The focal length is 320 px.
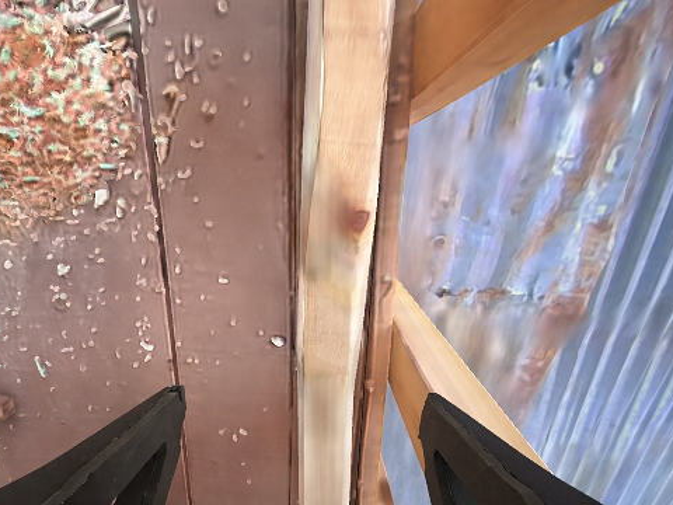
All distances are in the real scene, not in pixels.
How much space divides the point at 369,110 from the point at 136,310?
0.21m

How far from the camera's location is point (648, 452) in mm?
1240

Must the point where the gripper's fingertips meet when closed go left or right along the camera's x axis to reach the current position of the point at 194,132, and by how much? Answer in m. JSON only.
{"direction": "left", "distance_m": 0.081}

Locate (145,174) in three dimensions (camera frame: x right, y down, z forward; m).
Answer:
(-0.130, -0.053, 0.198)

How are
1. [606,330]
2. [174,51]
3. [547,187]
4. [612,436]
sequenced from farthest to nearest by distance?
[612,436] > [606,330] > [547,187] > [174,51]

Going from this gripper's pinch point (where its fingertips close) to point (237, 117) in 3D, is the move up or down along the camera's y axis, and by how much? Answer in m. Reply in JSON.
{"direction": "up", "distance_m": 0.130}

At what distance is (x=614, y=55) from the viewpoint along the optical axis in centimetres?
61.3

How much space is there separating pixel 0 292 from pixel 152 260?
122 millimetres

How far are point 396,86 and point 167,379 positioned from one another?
0.885ft

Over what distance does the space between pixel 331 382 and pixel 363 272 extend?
82 millimetres

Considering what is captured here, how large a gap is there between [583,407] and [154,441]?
1.40 metres

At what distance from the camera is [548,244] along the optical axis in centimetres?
75.4

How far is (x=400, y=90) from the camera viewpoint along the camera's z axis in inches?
8.13

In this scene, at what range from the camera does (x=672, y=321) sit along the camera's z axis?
0.99 meters

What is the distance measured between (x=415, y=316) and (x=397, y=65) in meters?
0.18

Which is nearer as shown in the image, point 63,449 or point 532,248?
point 63,449

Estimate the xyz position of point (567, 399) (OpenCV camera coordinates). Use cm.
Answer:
(69.9, 45.4, 108.9)

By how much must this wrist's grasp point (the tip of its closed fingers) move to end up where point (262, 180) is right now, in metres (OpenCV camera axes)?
(-0.039, -0.092, 0.113)

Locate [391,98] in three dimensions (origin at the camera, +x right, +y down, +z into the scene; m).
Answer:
(0.032, -0.097, 0.207)

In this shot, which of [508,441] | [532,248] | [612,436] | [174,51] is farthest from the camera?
[612,436]

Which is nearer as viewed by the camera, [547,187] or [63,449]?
[63,449]

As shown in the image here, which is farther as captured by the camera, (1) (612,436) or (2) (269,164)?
(1) (612,436)

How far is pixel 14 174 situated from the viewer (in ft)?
0.60

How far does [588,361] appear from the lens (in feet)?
3.34

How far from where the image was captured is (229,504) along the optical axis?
0.27 metres

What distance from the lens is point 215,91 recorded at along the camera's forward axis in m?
0.19

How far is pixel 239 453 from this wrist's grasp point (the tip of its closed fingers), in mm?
220
